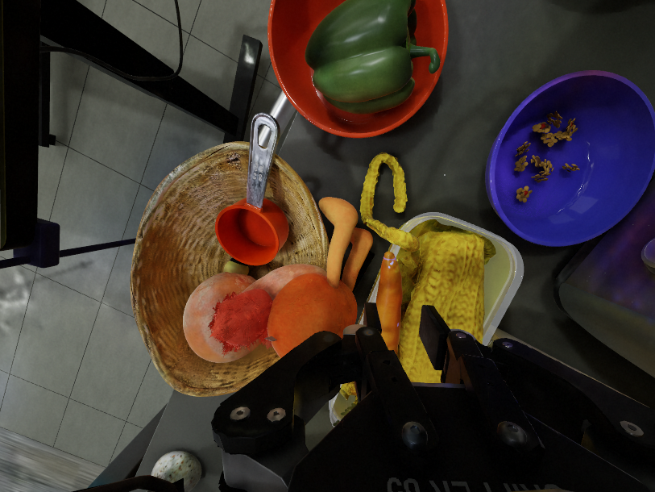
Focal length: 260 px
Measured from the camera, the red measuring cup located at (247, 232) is 28.4 centimeters away.
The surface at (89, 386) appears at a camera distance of 141.2 centimeters.
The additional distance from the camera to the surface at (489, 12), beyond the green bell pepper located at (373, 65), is 4.9 centimeters.
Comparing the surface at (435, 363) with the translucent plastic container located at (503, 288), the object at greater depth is the translucent plastic container located at (503, 288).
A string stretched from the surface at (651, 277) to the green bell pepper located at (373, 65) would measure 25.9 centimeters.
